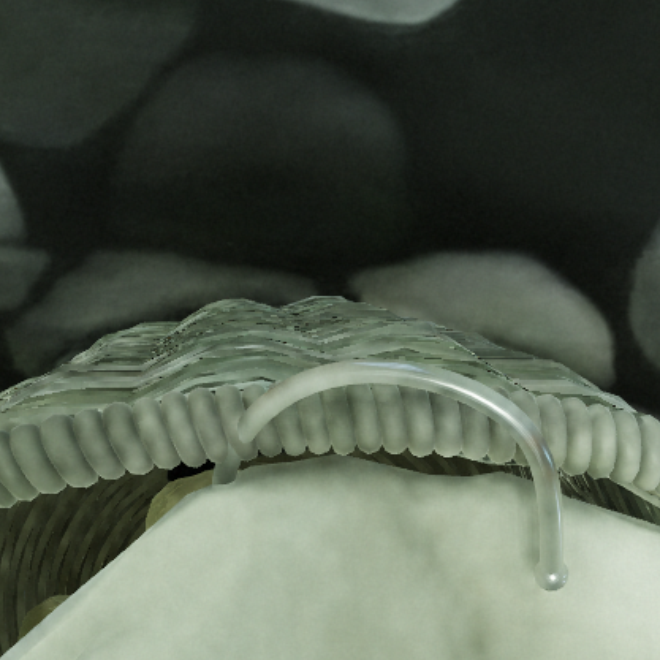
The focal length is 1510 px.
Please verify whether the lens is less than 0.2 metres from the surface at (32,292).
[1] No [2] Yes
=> [1] No
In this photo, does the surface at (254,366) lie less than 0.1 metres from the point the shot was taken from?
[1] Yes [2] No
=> [2] No
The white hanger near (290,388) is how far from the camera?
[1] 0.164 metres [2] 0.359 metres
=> [1] 0.164 metres
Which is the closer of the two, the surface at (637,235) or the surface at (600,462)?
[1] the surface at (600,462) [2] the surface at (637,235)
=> [1] the surface at (600,462)
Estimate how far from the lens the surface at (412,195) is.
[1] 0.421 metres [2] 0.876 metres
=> [1] 0.421 metres
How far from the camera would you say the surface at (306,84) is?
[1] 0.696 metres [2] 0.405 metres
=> [2] 0.405 metres
